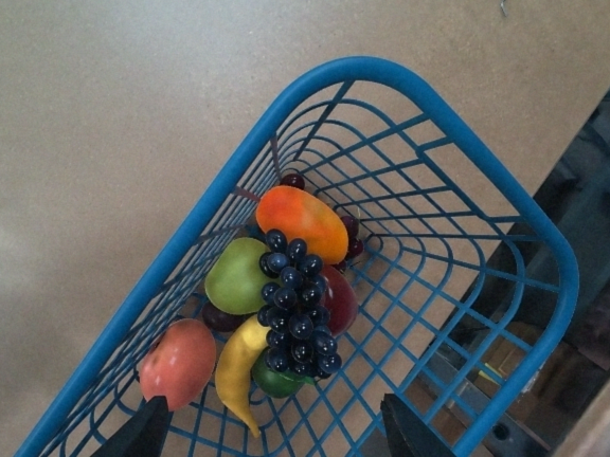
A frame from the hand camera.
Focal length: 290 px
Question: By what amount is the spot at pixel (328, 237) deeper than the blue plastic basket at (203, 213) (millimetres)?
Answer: The spot at pixel (328, 237) is 150 millimetres farther back.

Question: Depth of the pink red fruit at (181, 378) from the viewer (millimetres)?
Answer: Roughly 231 millimetres.

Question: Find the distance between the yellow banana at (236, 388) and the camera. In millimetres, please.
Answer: Approximately 293 millimetres.

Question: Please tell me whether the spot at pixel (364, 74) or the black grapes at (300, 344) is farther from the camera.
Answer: Probably the black grapes at (300, 344).

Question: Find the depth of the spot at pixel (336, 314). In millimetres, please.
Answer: Roughly 266 millimetres.

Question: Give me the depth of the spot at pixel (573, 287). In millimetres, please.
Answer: The depth is 198 millimetres.

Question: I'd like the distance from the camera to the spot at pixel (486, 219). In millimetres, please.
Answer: I'd say 202 millimetres.

